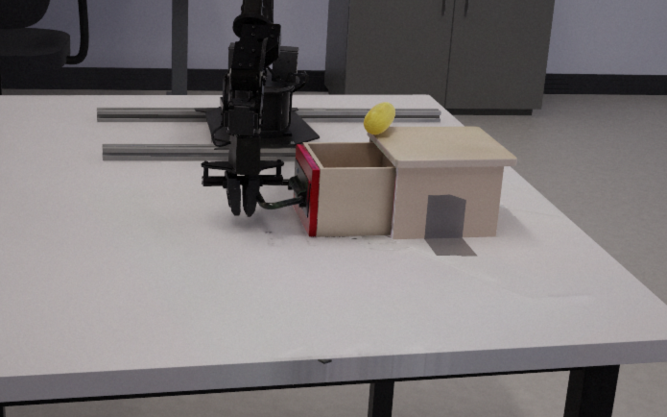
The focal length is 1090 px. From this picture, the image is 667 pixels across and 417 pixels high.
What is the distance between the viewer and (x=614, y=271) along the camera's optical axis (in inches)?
50.75

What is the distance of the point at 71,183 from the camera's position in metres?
1.473

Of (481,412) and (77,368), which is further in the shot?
(481,412)

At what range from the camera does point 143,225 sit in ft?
4.405

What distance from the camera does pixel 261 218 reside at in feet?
4.557

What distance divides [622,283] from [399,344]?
32.4 centimetres

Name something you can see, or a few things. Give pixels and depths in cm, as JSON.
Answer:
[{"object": "yellow vegetable", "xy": [387, 112], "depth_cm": 140.0}, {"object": "open drawer", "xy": [356, 197], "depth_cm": 133.0}, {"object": "wooden drawer box", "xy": [480, 159], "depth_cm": 132.7}]

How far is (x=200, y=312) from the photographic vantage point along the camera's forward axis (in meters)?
1.118

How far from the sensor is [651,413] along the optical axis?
2.433 m

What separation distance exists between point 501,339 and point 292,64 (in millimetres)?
669

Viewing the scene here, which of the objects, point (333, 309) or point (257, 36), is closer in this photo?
point (333, 309)

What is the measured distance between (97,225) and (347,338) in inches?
16.07

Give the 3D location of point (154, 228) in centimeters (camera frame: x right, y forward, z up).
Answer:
(-21.9, 133.5, -2.4)

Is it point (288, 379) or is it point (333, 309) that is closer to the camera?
point (288, 379)

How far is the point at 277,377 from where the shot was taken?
1.034 metres

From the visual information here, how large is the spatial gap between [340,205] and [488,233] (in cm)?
19.3

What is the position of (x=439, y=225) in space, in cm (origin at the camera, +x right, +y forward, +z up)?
(13.0, 135.1, -2.1)

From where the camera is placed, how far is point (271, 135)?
1.644 metres
